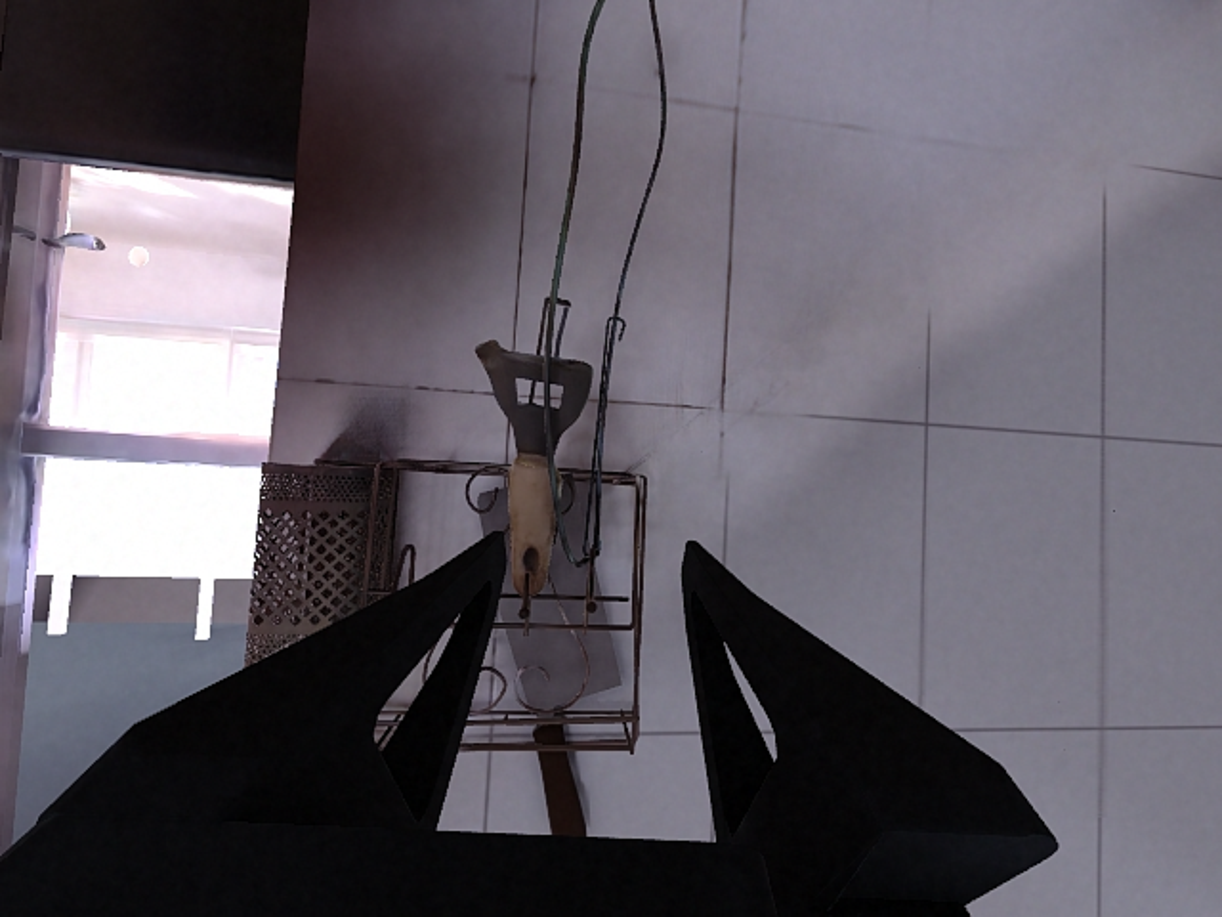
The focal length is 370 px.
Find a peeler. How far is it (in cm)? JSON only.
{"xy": [510, 367], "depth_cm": 19.5}
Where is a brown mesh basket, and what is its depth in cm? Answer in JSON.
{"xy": [256, 627], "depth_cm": 25.1}
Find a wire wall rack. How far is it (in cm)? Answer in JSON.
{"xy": [592, 608], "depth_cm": 20.5}
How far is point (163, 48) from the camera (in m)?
0.513
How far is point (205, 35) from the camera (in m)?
0.520
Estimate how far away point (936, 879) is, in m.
0.043
